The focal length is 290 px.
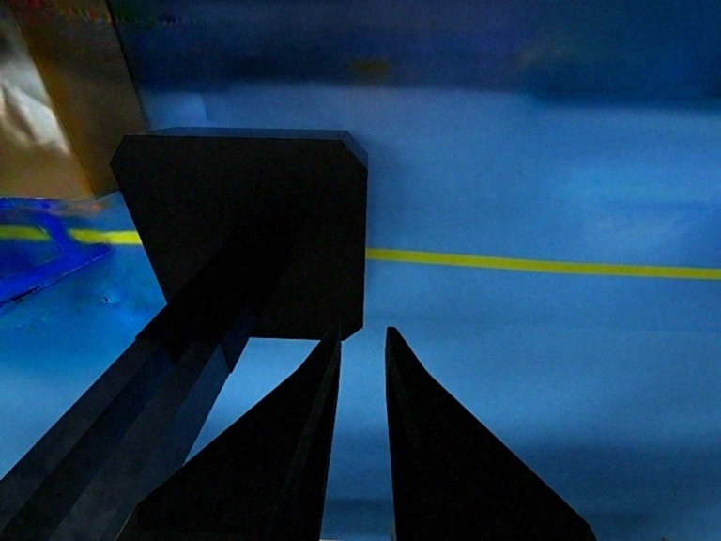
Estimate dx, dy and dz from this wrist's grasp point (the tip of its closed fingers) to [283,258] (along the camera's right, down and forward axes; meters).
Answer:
(-0.214, -0.059, 0.681)

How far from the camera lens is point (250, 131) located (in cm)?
75.3

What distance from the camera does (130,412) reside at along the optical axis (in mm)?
414

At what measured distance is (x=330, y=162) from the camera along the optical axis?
65.9 cm

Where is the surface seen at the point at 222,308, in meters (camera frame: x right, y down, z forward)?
(-0.261, 0.072, 0.544)

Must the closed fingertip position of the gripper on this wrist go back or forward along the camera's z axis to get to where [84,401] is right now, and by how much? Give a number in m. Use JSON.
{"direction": "forward", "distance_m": 0.267}

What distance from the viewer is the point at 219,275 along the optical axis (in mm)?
647

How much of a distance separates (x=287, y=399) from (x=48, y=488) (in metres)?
0.45

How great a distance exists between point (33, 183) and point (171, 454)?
76.6 cm

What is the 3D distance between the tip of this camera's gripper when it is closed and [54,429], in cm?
46.8

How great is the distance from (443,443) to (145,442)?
16.73 inches

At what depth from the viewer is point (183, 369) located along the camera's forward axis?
1.399 feet

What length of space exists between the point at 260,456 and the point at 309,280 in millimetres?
791

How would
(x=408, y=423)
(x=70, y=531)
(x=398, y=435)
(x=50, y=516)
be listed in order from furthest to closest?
(x=50, y=516) > (x=70, y=531) > (x=398, y=435) > (x=408, y=423)

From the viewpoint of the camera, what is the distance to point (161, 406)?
1.234 feet

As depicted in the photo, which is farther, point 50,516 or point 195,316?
point 195,316

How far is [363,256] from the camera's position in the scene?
0.78 meters

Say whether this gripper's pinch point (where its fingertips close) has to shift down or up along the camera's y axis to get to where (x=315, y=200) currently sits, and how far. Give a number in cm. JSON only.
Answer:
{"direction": "up", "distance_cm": 19.7}

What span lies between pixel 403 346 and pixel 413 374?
0.02 metres

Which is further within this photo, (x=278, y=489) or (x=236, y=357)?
(x=236, y=357)

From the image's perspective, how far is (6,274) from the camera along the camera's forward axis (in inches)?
41.06

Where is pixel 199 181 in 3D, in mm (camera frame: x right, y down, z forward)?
(-385, -212, 690)

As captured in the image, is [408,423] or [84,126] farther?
[84,126]

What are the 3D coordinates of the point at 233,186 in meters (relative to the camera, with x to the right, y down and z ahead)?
(-0.306, -0.202, 0.694)

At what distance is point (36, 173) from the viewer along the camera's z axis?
0.67 m

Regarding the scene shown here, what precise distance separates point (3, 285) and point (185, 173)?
651mm

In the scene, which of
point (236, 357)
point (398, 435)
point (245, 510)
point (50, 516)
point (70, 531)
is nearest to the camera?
point (245, 510)
